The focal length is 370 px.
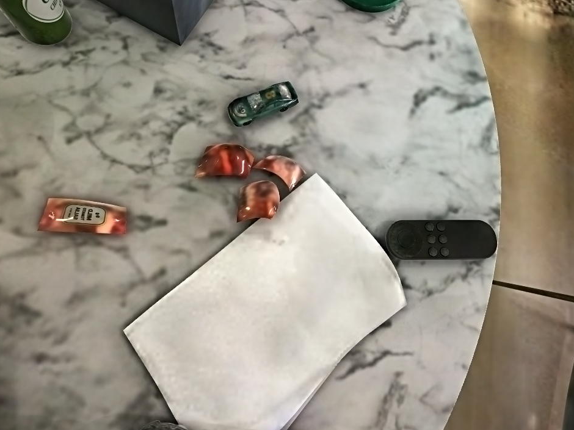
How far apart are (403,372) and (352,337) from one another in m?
0.060

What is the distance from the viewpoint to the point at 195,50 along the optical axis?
0.383 m

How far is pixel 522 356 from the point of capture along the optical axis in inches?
43.35

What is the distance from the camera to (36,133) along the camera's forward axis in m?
0.345

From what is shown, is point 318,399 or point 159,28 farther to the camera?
point 159,28

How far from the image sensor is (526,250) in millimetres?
1182

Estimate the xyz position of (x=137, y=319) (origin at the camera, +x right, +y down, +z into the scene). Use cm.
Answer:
(-12.3, 8.7, 30.8)

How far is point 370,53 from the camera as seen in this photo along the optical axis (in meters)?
0.406

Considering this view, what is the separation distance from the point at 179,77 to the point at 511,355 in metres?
1.210

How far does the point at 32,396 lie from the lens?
0.974 ft

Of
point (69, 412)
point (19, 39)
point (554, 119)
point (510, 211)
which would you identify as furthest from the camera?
point (554, 119)

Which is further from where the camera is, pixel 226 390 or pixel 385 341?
pixel 385 341

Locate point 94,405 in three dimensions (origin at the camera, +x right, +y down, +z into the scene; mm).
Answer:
(-153, 153, 300)

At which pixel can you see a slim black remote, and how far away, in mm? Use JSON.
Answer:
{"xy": [412, 232], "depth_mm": 347}

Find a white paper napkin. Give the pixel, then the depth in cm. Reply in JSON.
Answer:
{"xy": [233, 355], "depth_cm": 31.5}

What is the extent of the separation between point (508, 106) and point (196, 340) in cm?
141.6

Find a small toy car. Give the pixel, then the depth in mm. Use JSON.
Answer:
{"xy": [281, 99], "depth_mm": 359}

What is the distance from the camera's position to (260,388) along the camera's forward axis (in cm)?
31.1

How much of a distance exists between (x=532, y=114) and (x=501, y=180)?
1.004 feet

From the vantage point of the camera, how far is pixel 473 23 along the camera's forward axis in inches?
54.12
